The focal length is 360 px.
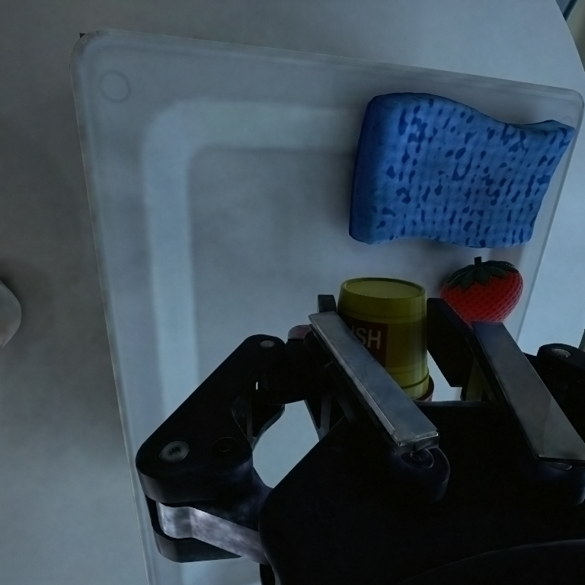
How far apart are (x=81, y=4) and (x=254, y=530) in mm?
330

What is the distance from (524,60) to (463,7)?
0.09m

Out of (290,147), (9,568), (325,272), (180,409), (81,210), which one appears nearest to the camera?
(180,409)

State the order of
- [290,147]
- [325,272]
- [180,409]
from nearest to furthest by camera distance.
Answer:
[180,409] → [290,147] → [325,272]

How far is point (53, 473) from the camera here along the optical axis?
1.182ft

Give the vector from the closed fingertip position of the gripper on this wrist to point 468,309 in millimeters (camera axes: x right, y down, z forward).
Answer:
(57, -2, 30)

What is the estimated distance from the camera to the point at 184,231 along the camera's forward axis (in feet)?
0.56

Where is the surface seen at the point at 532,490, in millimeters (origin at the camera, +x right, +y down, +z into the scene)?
(45, 37, 67)

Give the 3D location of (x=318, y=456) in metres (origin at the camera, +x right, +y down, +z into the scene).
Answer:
(0.006, 0.035, 0.077)

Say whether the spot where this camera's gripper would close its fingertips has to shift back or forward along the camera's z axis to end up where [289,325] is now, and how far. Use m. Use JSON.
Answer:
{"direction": "forward", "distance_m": 0.038}

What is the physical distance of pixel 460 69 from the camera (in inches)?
13.57

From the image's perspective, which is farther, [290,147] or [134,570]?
[134,570]

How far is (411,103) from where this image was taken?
0.494 ft

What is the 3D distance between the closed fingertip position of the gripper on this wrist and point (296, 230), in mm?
61

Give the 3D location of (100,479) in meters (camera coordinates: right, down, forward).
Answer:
(-0.202, 0.196, 0.379)

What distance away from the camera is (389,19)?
1.016ft

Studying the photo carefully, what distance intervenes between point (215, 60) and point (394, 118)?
0.251 ft

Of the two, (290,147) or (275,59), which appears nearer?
(275,59)

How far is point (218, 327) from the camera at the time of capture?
0.19 metres

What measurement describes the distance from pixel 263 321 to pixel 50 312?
0.22 metres

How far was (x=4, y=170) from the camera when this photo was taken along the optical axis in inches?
10.41

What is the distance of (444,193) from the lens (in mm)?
181

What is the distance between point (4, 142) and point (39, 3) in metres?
0.10

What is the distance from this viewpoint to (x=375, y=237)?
17.5 cm

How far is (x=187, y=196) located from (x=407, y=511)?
0.15m

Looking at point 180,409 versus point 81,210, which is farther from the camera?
point 81,210

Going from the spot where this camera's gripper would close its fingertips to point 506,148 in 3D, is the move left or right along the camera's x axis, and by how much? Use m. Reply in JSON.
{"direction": "right", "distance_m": 0.066}
